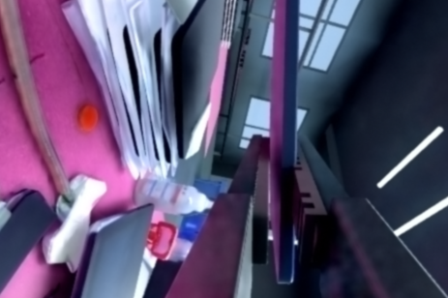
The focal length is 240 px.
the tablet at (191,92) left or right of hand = Left.
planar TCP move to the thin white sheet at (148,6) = Left 9.6 cm / up 7.4 cm.
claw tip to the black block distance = 19.5 cm.
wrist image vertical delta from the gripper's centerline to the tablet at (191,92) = Up 0.5 cm.
